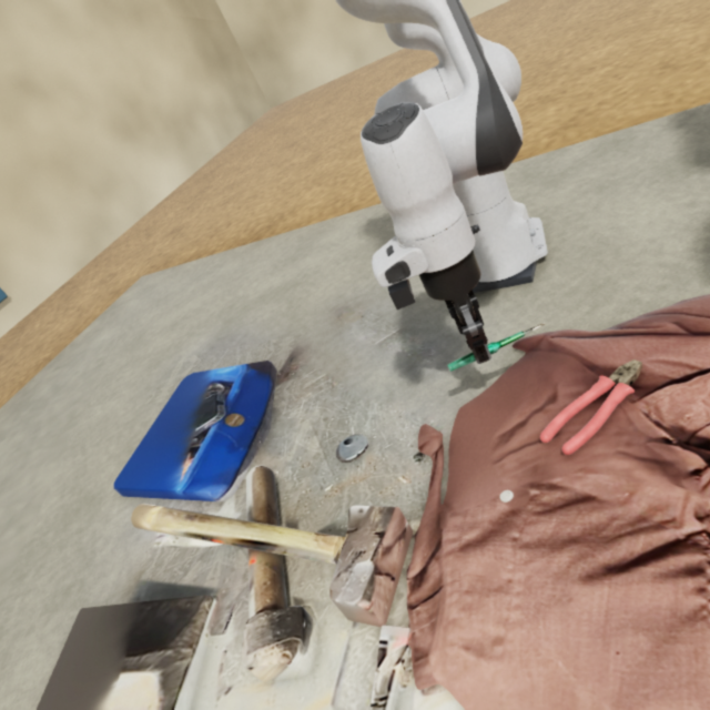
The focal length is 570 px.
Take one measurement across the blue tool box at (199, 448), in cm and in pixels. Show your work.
True size ≈ 34.9 cm
Edge pixels: (166, 499), (258, 361)
Apparent size = √((258 − 166)² + (499 − 361)²) = 166 px
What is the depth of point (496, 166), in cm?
69.4
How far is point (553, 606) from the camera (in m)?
0.555
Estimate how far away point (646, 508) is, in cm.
58.7
